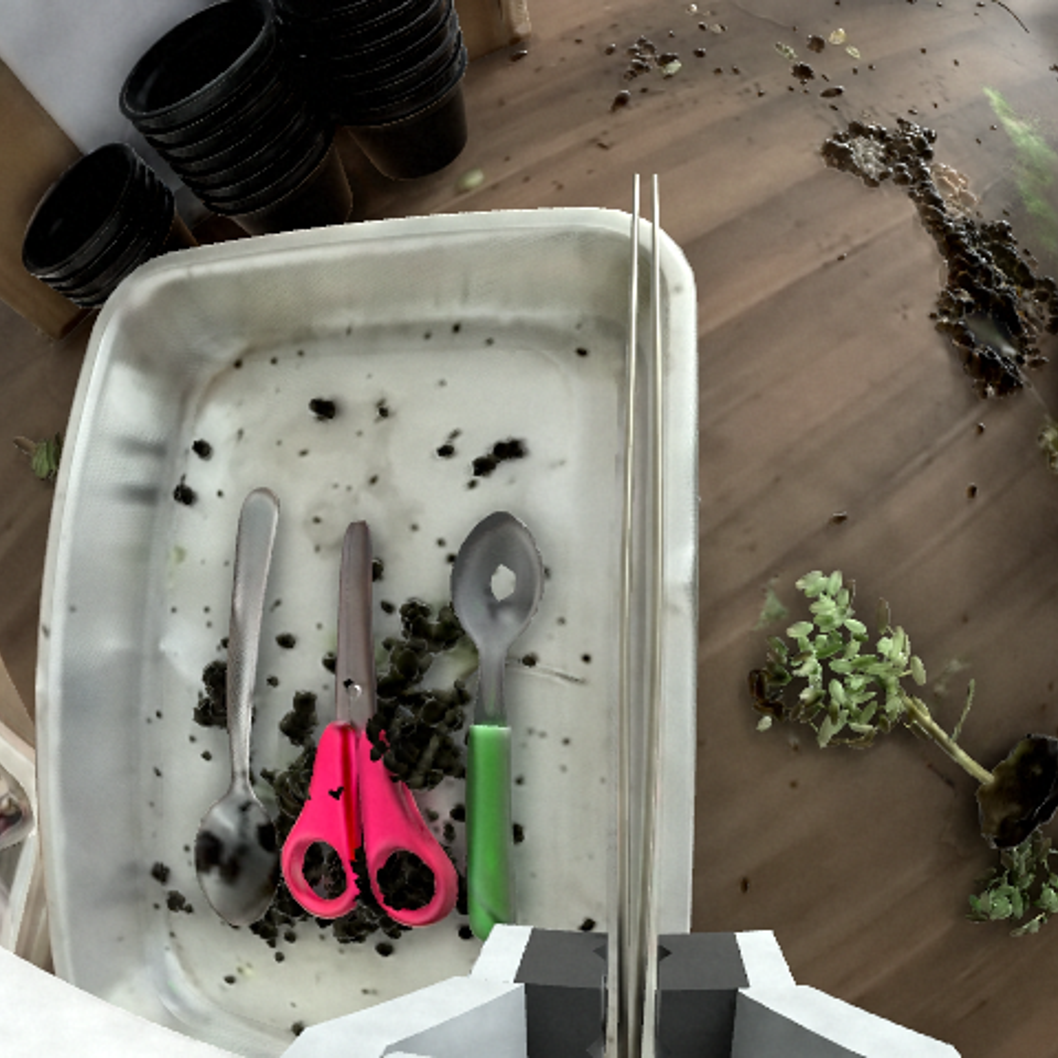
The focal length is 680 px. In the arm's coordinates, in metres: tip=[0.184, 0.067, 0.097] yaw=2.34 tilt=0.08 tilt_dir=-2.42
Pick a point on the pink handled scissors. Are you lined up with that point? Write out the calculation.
Pink handled scissors: pixel (400, 812)
Spot straight below the gripper: (637, 804)
Gap right in the picture ≈ -0.073 m
Gap up in the picture ≈ -0.007 m
Picture right, in the arm's axes = (cos(yaw), sin(yaw)) = (cos(2.34), sin(2.34)) = (-0.696, 0.718)
Picture up, in the arm's axes = (-sin(yaw), cos(yaw)) = (-0.718, -0.696)
Move = gap right × picture right + gap up × picture up = -0.073 × (-0.696, 0.718) + (-0.007) × (-0.718, -0.696) = (0.056, -0.048) m
New position = tip + move = (0.184, 0.067) + (0.056, -0.048) = (0.240, 0.019) m
Distance to move = √(0.056² + (-0.048)²) = 0.074 m
Lined up (within 0.02 m)? 0.074 ≥ 0.02, so no
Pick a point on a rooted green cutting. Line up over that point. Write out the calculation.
Rooted green cutting: pixel (1032, 787)
Spot straight below the gripper: (637, 804)
Gap right in the picture ≈ 0.124 m
Gap up in the picture ≈ 0.002 m
Picture right, in the arm's axes = (cos(yaw), sin(yaw)) = (cos(2.34), sin(2.34)) = (-0.696, 0.718)
Picture up, in the arm's axes = (-sin(yaw), cos(yaw)) = (-0.718, -0.696)
Move = gap right × picture right + gap up × picture up = 0.124 × (-0.696, 0.718) + 0.002 × (-0.718, -0.696) = (-0.088, 0.088) m
New position = tip + move = (0.184, 0.067) + (-0.088, 0.088) = (0.096, 0.155) m
Distance to move = √((-0.088)² + 0.088²) = 0.124 m
Lined up before moving (within 0.02 m)? 0.124 ≥ 0.02, so no
